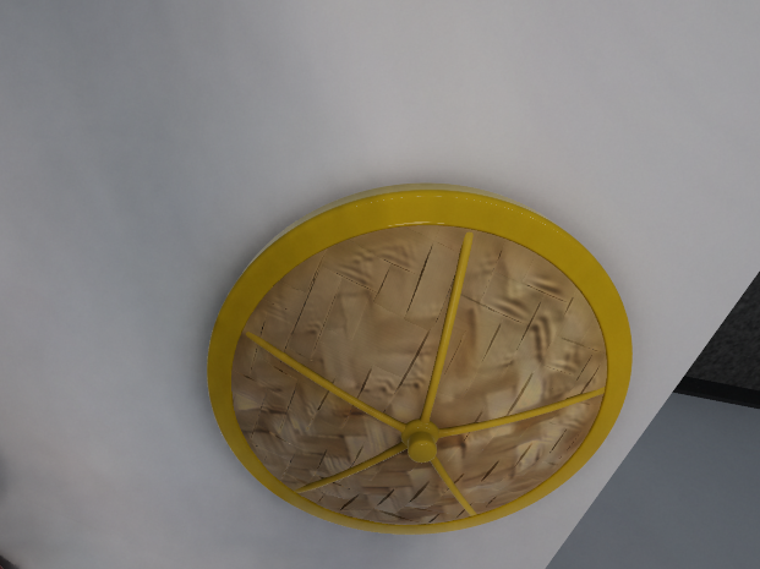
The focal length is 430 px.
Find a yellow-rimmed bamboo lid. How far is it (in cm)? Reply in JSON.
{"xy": [337, 372], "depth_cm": 19.8}
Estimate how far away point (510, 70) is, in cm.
16.6
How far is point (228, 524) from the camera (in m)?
0.305
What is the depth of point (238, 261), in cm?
20.6
